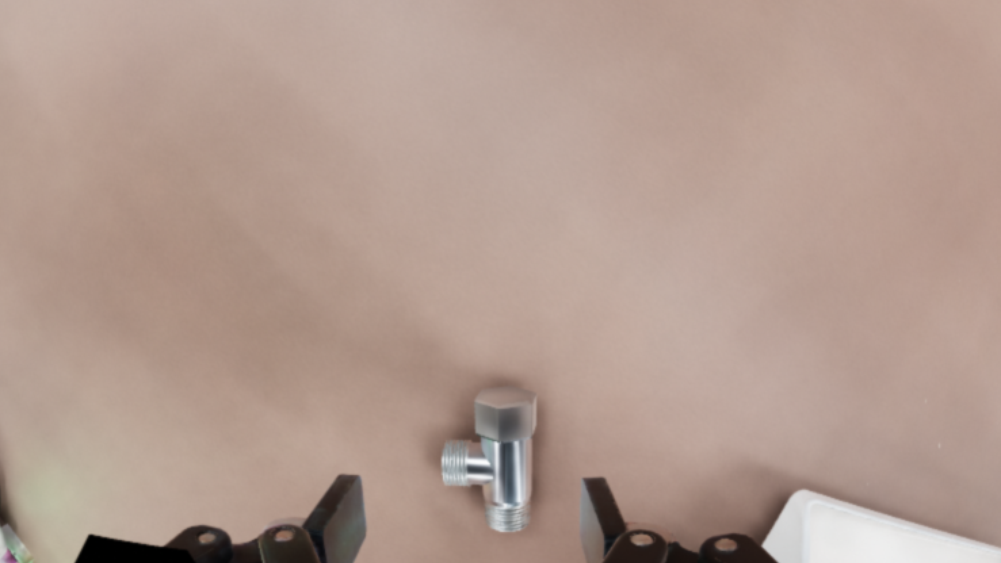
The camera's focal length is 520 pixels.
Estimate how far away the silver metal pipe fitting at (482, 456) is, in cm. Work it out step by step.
True size ≈ 3.6 cm
Endpoints: (441, 454), (532, 460)
Size in the image = √((532 - 441)² + (460 - 454)²) = 91 px
Depth = focal length · true size / size in the image = 520 · 3.6 / 91 = 20.6 cm
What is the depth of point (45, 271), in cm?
19.7
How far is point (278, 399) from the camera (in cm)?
21.0
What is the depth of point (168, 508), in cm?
21.1
